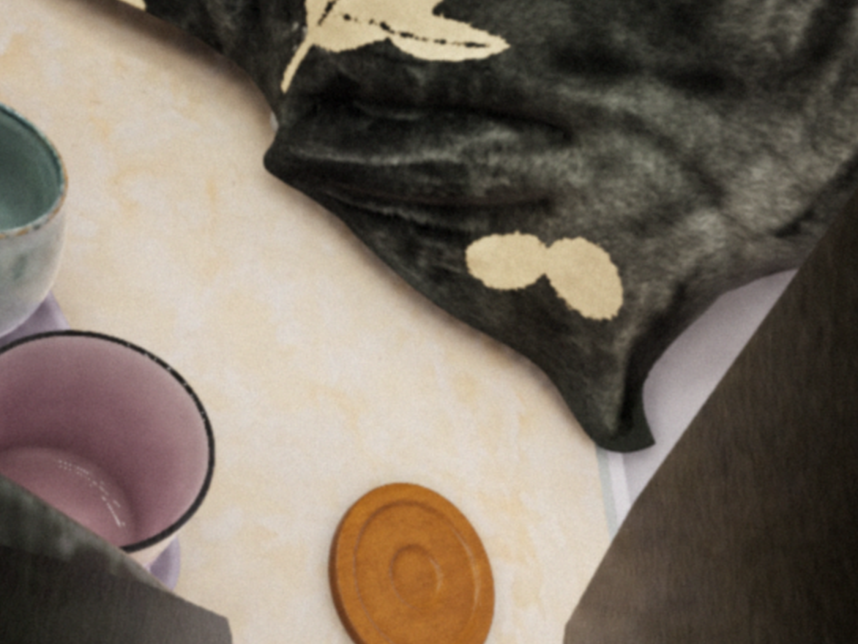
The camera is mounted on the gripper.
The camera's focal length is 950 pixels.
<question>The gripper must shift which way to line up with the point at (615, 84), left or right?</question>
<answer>Right.</answer>
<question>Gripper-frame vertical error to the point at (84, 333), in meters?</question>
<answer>0.057 metres down.</answer>
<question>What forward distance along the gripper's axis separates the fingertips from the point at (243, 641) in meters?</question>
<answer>~0.336 metres.</answer>
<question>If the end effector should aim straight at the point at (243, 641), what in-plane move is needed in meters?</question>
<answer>0.095 metres to the left, 0.235 metres down.</answer>
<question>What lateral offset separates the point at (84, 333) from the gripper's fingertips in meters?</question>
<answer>0.130 metres to the left.</answer>
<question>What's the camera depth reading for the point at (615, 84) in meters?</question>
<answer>~0.492 metres.</answer>
